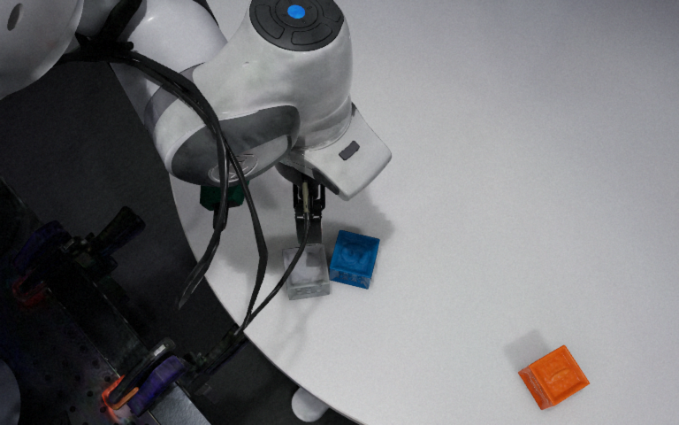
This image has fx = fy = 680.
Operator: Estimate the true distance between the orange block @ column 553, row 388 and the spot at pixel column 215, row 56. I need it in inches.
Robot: About 22.2 inches, straight-line.
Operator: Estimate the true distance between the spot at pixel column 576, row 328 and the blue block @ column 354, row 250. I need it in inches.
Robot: About 12.1 inches, straight-line.
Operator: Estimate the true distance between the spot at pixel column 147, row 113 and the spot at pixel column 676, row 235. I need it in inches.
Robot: About 29.4 inches, straight-line.
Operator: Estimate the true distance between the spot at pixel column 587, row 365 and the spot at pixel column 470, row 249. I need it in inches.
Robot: About 8.2 inches, straight-line.
